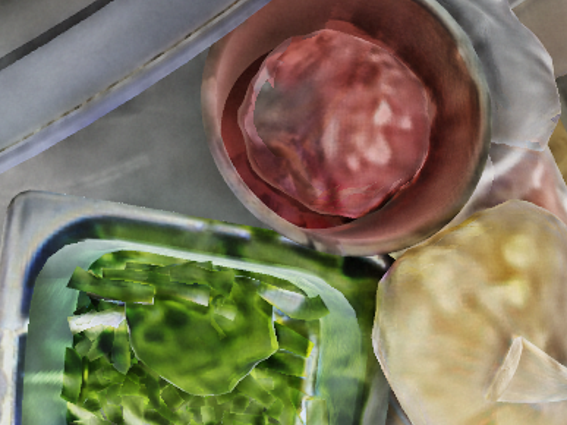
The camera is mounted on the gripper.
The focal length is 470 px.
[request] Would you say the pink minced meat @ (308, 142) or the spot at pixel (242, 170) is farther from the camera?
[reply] The spot at pixel (242, 170)
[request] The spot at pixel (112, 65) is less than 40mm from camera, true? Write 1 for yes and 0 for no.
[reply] 0
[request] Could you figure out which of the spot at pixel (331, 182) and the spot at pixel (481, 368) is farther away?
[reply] The spot at pixel (331, 182)
